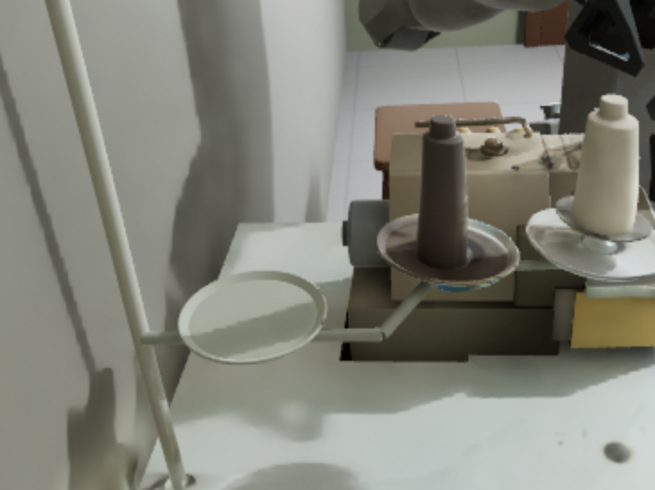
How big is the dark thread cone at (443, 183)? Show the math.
Actual size ≈ 12.1 cm
Edges: (443, 114), (443, 268)
Apparent size = 268 - 114 = 154 px
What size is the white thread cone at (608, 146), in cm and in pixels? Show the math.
Actual size ≈ 10.8 cm
Edges: (600, 234), (614, 95)
Apparent size = sqrt((614 - 600)^2 + (234 - 95)^2) = 140 px
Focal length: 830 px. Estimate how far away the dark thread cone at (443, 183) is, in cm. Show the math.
Distance from the camera = focal length * actual size / apparent size = 830 * 12.1 / 154 = 65.2 cm
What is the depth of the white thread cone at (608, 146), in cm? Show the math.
Distance from the camera = focal length * actual size / apparent size = 830 * 10.8 / 140 = 64.0 cm
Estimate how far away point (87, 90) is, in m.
0.535
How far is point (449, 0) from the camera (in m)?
1.044
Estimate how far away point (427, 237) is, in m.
0.640
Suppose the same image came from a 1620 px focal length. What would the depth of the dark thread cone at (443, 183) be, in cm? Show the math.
Distance from the camera = focal length * actual size / apparent size = 1620 * 12.1 / 154 = 127.3 cm
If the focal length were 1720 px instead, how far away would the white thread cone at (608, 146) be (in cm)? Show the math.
Distance from the camera = focal length * actual size / apparent size = 1720 * 10.8 / 140 = 132.7 cm
